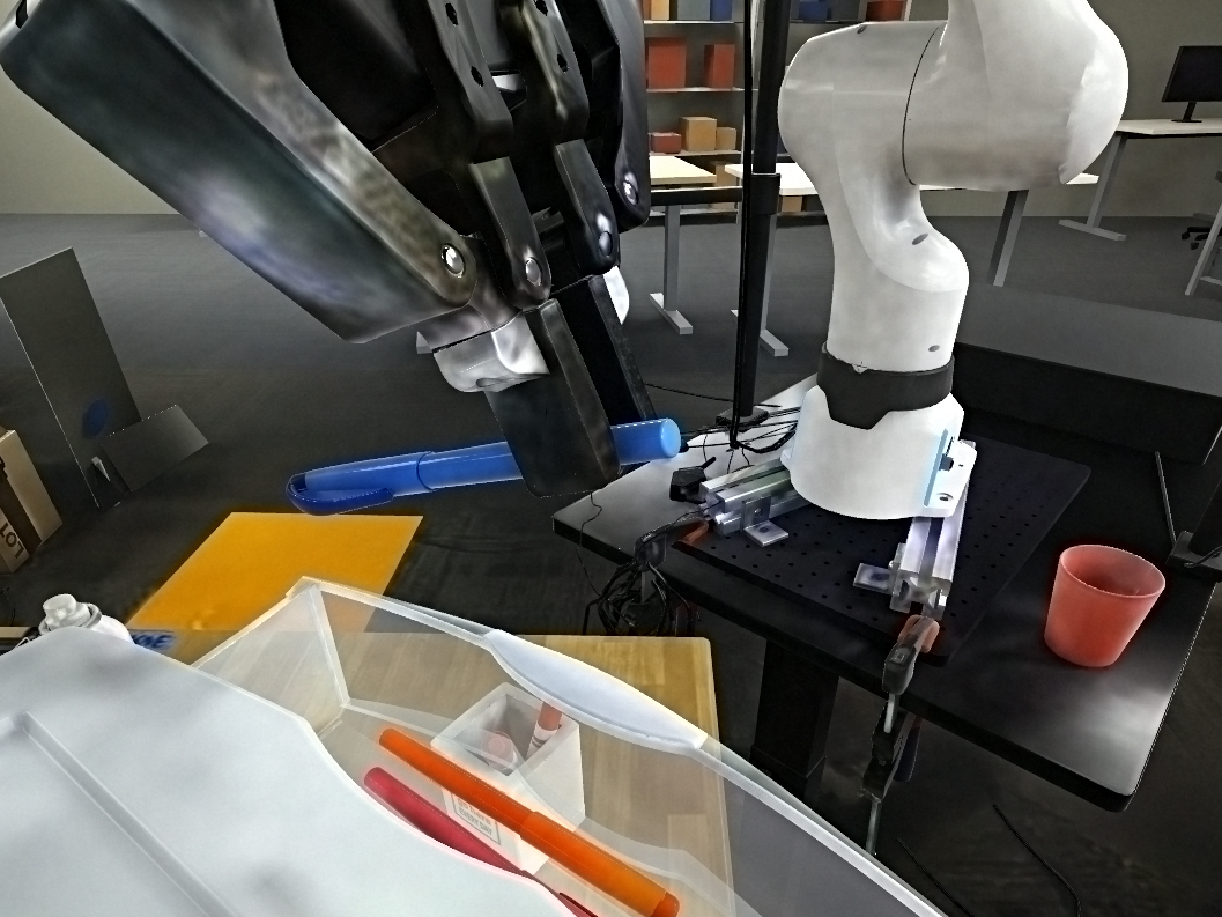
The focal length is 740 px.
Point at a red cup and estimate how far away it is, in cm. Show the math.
Position in the image: (1087, 628)
Opposite edges: (1092, 667), (1117, 548)
Apparent span = √((1117 - 1092)² + (667 - 548)²) = 122 px
True span ≈ 10.3 cm
Distance from the camera = focal length × true span / apparent span = 740 × 10.3 / 122 = 62.5 cm
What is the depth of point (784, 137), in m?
0.620
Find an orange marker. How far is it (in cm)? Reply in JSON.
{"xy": [489, 800], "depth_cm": 26.3}
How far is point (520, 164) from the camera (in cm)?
14.6
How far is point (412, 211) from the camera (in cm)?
11.2
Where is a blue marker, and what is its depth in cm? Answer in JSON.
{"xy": [489, 466], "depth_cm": 18.0}
